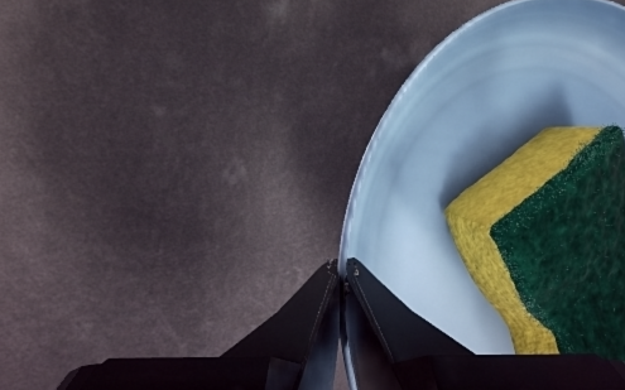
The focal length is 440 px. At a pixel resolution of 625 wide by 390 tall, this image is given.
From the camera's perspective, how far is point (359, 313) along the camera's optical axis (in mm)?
101

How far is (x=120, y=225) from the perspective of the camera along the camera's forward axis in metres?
0.204

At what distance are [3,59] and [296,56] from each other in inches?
4.98

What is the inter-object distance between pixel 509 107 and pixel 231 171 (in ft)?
0.421

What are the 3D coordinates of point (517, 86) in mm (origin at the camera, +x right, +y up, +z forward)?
(80, 42, 167)

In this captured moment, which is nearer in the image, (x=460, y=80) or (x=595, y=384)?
(x=595, y=384)

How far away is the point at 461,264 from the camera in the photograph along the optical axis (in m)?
0.159

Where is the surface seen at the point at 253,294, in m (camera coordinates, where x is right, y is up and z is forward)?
(-0.029, -0.050, 0.225)

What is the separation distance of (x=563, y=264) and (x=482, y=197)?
0.105 ft

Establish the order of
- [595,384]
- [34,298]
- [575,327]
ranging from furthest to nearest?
[34,298]
[575,327]
[595,384]

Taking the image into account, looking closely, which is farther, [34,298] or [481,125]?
[34,298]

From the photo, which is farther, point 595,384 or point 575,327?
point 575,327

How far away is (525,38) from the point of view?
0.161 meters

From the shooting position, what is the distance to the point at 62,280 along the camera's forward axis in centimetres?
19.8

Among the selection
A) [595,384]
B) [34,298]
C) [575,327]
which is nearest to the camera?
[595,384]

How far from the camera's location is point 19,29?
188 millimetres

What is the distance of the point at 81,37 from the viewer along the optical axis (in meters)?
0.195

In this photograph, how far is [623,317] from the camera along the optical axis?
151mm

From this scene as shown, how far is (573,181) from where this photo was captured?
0.134 metres

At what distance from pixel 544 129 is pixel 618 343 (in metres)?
0.081

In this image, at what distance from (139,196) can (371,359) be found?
0.493 feet

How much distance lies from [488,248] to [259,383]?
0.346 feet

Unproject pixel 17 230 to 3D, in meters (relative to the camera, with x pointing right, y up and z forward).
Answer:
(-0.123, -0.015, 0.191)
